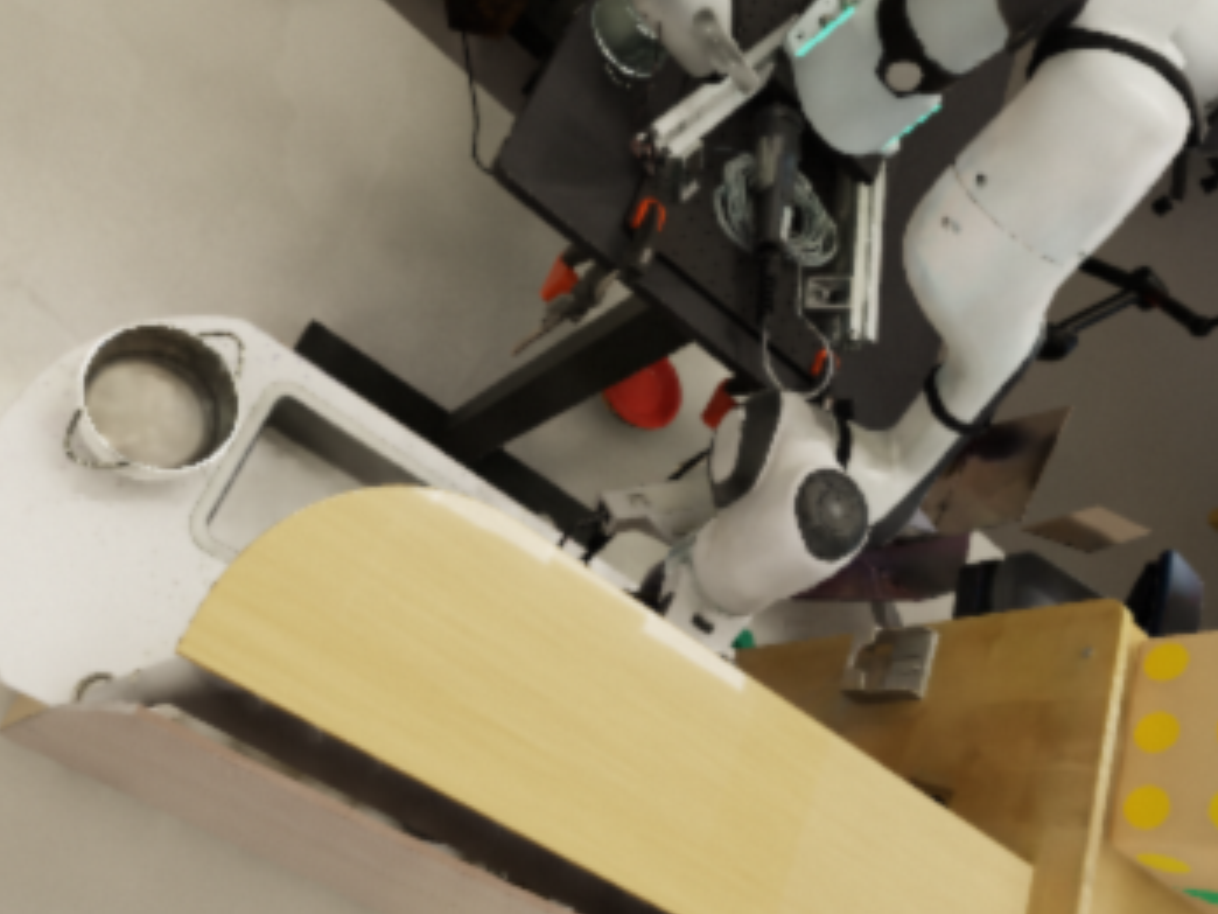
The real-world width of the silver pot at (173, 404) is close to 13.7 cm.
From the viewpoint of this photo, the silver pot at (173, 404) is 91.7 cm away.
